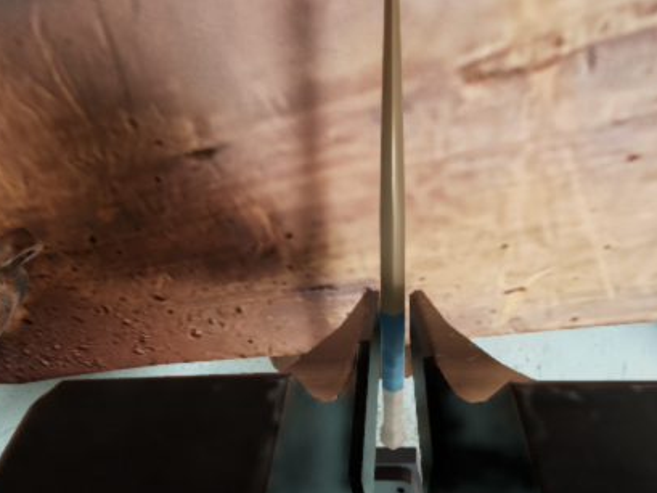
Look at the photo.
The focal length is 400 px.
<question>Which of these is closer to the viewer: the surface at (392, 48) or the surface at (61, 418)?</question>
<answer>The surface at (61, 418)</answer>
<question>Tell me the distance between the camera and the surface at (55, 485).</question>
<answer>3.1 centimetres</answer>
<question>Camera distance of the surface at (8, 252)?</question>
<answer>21.4 centimetres</answer>
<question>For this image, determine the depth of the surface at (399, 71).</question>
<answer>9.5 centimetres</answer>
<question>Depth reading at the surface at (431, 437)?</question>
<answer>7.6 centimetres</answer>
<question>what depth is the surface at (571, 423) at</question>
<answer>2.8 centimetres</answer>
